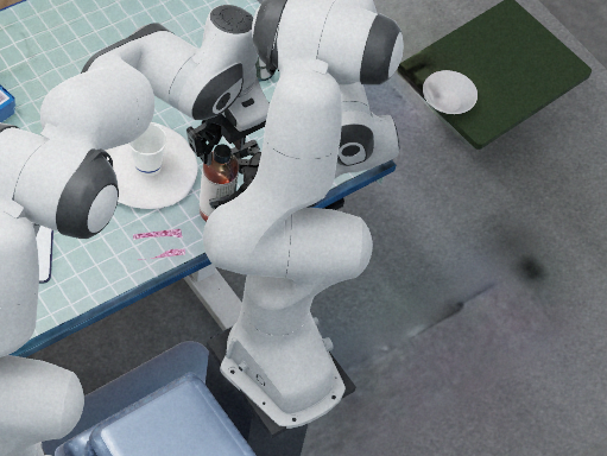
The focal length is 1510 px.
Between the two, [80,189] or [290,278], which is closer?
[80,189]

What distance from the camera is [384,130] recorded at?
256.3 cm

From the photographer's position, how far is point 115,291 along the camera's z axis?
2608 mm

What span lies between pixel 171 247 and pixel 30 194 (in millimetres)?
749

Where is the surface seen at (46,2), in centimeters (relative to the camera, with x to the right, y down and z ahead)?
(-50.3, -44.2, 295.1)

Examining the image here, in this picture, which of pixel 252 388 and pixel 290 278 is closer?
pixel 290 278

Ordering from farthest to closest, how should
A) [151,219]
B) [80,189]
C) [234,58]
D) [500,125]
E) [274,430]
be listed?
[500,125], [151,219], [274,430], [234,58], [80,189]

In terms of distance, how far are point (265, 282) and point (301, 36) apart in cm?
43.5

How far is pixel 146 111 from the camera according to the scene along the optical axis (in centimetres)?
207.0

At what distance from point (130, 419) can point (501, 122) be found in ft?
4.935

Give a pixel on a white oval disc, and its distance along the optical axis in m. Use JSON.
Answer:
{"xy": [457, 89], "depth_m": 3.644}

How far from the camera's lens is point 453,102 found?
11.915 feet

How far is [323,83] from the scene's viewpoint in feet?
6.906

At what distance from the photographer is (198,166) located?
2777 millimetres

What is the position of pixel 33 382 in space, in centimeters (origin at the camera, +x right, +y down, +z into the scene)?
(-36.8, 21.2, 206.1)

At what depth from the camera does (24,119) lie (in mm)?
2789

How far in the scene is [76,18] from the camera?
2.939 meters

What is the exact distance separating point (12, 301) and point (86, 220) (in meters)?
0.146
